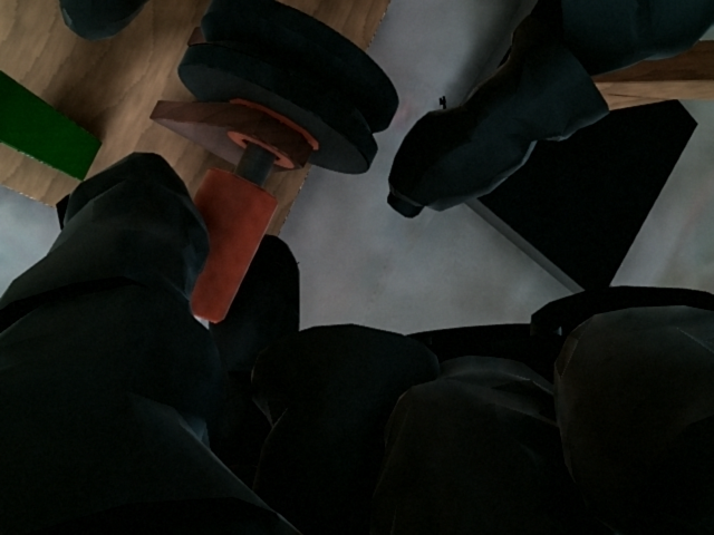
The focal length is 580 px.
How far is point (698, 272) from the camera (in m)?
0.23
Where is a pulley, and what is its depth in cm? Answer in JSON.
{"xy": [271, 59], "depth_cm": 9.3}
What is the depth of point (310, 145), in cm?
11.0
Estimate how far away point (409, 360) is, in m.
0.06
